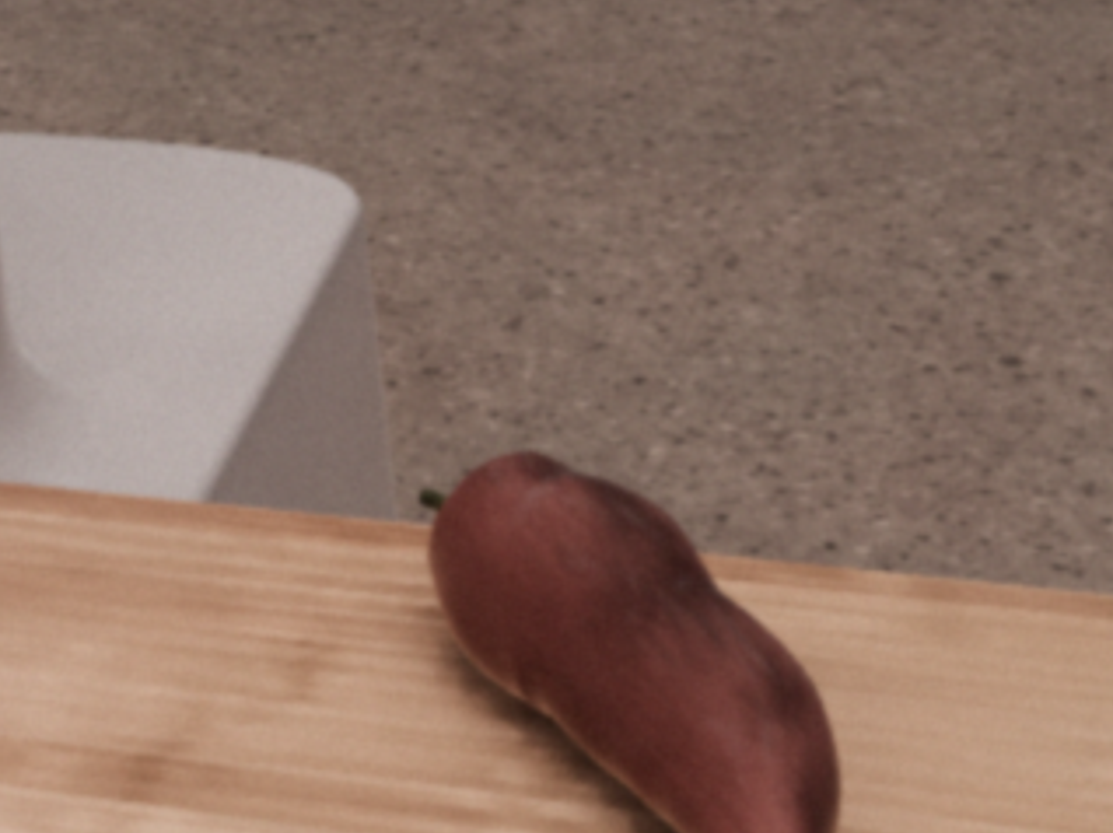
[request] How far off is the dark red chili pepper seen at column 596, row 624 from whoever took this picture in inches?
[reply] 16.2 inches
[request] Is the dark red chili pepper seen at column 596, row 624's width under 2 inches? Answer yes or no.
[reply] yes
